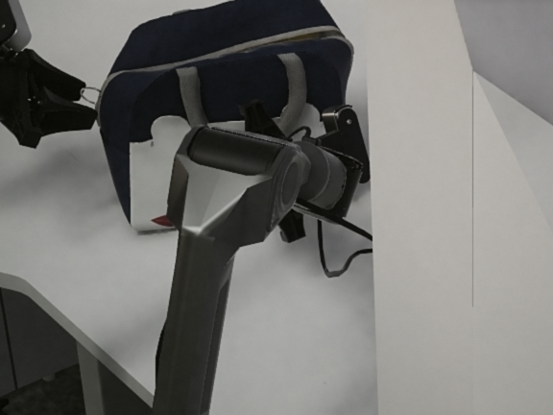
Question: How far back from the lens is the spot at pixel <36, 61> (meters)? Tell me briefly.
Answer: Maybe 2.66 m.

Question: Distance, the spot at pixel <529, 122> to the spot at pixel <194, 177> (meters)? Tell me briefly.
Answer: Around 0.74 m, point to point.

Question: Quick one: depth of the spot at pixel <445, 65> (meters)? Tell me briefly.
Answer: It's about 1.21 m away.

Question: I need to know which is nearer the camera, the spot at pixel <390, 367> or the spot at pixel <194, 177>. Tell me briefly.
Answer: I'd say the spot at pixel <390, 367>.

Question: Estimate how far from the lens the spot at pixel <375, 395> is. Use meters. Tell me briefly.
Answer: I'd say 2.53 m.

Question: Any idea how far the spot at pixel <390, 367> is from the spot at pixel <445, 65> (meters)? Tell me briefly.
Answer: approx 0.50 m

